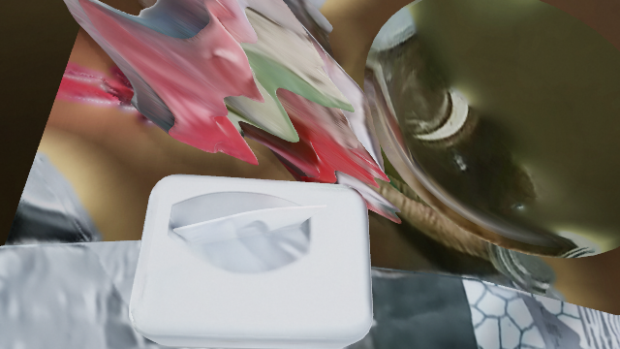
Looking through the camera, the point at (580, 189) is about 51.1 cm away.
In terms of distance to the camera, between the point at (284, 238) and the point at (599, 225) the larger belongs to the point at (599, 225).
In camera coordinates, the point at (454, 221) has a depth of 41.9 cm.
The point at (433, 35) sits 55.8 cm from the camera.
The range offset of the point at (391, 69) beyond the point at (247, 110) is 7.4 cm.
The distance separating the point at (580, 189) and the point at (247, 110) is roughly 38.4 cm.
